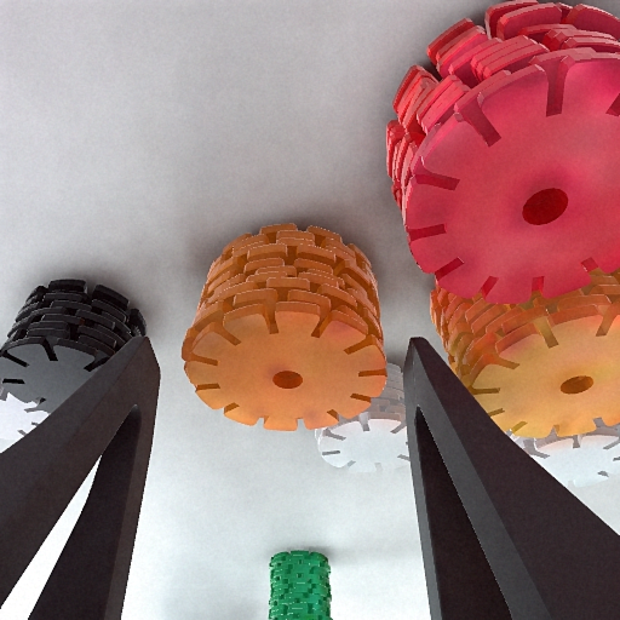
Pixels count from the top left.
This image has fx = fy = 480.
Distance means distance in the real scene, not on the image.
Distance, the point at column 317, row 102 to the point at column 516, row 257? 46 mm
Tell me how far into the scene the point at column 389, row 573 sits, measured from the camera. It's about 301 mm away.
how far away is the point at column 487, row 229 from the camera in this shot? Close to 77 mm.
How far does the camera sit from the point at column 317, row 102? Its depth is about 91 mm.
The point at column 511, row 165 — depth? Approximately 69 mm.
